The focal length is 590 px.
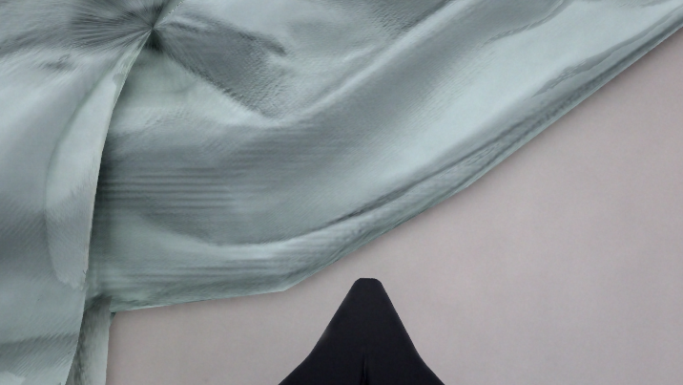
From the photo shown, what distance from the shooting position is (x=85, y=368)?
0.885ft

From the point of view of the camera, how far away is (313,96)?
0.703 ft

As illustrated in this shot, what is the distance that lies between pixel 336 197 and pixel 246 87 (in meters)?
0.065

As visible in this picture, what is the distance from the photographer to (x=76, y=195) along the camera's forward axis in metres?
0.212

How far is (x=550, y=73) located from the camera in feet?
0.824

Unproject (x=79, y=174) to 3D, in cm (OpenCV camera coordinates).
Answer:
(-9.1, -0.6, 20.8)

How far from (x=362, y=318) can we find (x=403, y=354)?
0.013 metres

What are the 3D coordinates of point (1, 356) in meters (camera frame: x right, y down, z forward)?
(-0.134, 0.065, 0.237)

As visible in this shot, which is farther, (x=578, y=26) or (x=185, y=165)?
(x=578, y=26)

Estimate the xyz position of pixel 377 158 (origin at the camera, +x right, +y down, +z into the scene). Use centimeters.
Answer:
(1.5, -1.4, 24.7)

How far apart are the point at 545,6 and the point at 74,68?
0.594 ft

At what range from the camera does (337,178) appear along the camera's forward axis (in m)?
0.247

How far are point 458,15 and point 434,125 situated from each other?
0.150 ft

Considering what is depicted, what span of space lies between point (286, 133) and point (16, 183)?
9.1 cm

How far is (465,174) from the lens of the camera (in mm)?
268

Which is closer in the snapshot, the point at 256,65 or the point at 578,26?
the point at 256,65

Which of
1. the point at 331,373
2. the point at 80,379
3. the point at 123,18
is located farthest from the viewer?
the point at 80,379

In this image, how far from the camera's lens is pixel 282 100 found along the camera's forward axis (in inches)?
8.29

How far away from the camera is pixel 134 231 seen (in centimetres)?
24.9

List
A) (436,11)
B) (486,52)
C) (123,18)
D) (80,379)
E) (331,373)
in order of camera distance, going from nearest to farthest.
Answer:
1. (331,373)
2. (123,18)
3. (436,11)
4. (486,52)
5. (80,379)

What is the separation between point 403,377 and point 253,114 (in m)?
0.151

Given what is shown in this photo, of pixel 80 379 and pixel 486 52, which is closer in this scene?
pixel 486 52

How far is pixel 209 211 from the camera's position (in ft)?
0.793
